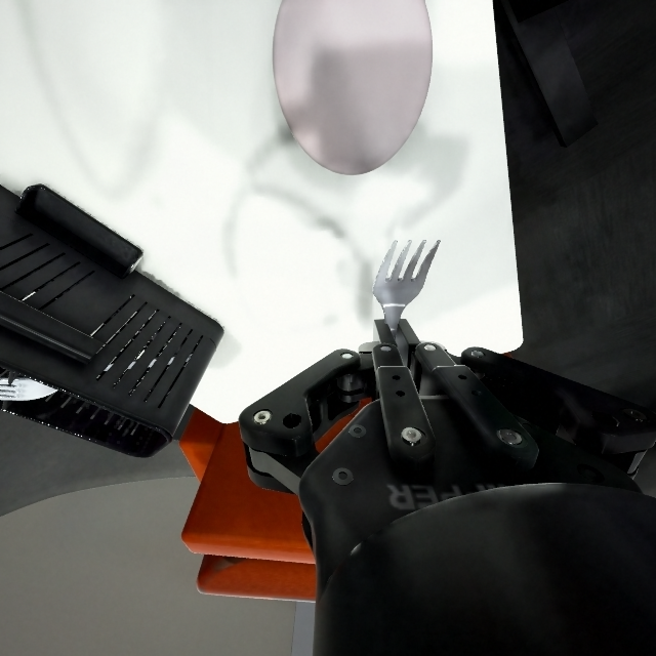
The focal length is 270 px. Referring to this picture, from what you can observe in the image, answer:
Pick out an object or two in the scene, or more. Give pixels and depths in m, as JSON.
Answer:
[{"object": "fork", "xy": [399, 291], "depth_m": 0.148}, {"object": "pale pink tableware", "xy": [328, 65], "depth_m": 0.118}]

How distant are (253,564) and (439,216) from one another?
2.026 ft

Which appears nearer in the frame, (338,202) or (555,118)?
(338,202)

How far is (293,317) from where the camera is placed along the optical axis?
0.260 m

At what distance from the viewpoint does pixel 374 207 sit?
0.193 metres

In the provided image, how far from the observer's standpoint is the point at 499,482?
0.218 feet

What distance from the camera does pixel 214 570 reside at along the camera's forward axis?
49.4 cm

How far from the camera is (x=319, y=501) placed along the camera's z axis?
63 millimetres

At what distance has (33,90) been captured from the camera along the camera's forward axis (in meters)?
0.160

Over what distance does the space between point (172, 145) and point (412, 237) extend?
0.172m

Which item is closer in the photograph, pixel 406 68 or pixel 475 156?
pixel 406 68

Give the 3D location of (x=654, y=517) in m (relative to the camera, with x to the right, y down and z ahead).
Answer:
(0.041, 0.024, 0.035)

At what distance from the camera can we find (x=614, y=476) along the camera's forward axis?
0.067 meters

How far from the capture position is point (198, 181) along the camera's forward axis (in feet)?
0.616

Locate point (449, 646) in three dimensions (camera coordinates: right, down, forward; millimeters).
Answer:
(13, 33, 28)

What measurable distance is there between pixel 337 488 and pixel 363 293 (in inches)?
7.42

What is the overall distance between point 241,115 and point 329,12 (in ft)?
0.247

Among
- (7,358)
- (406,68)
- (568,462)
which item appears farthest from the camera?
(7,358)
